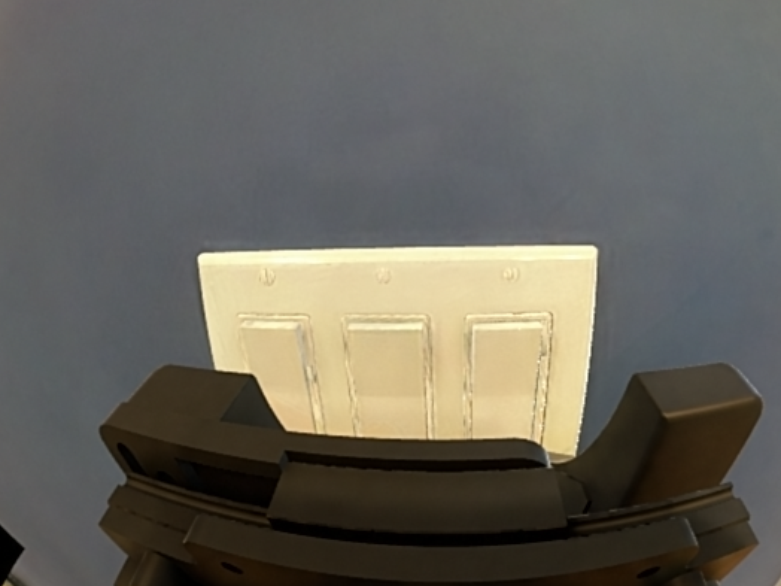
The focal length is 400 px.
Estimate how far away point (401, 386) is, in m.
0.148
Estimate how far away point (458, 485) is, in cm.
3.6
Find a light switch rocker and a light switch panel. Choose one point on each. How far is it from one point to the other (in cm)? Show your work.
Light switch rocker: pixel (508, 409), depth: about 14.9 cm
Light switch panel: pixel (503, 278), depth: about 14.2 cm
Difference in the image plane: about 5.3 cm
Depth difference = 14.9 - 14.2 = 0.7 cm
Distance = sqrt(difference in the image plane^2 + depth difference^2) = sqrt(5.3^2 + 0.7^2) = 5.3 cm
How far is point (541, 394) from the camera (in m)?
0.148
